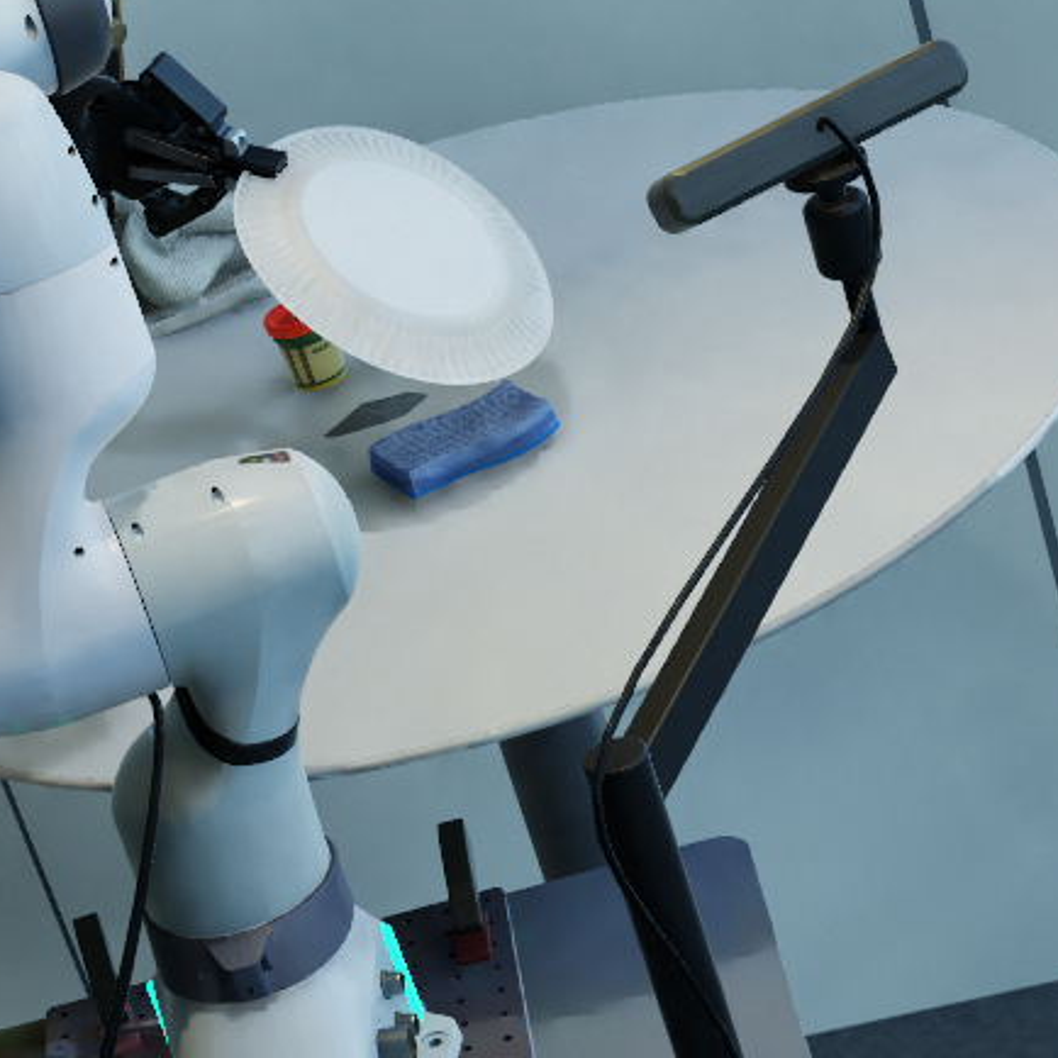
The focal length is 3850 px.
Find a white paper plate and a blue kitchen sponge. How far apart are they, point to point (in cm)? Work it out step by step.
White paper plate: pixel (381, 235), depth ~ 247.0 cm
Blue kitchen sponge: pixel (488, 425), depth ~ 253.4 cm
Gap in the image plane ~ 14.2 cm
Depth gap = 253.4 - 247.0 = 6.4 cm
Total distance = sqrt(gap in the image plane**2 + depth gap**2) = sqrt(14.2**2 + 6.4**2) = 15.6 cm
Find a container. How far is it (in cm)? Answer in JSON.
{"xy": [301, 359], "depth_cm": 269.7}
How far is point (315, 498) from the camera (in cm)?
209.0
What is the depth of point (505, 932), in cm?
240.1
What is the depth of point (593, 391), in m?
2.57
